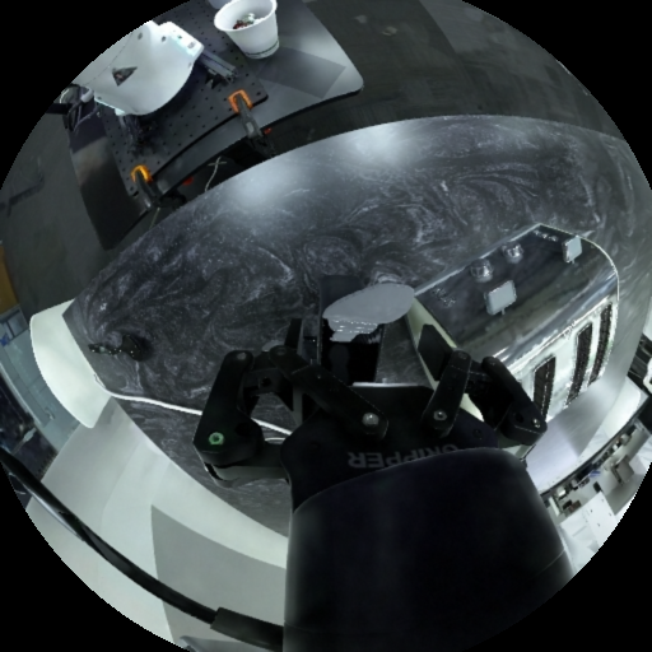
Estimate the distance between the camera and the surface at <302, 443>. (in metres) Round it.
0.07 m

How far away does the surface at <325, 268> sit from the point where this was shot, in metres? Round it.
0.31 m

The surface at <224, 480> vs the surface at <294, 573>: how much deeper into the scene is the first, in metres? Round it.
0.04 m

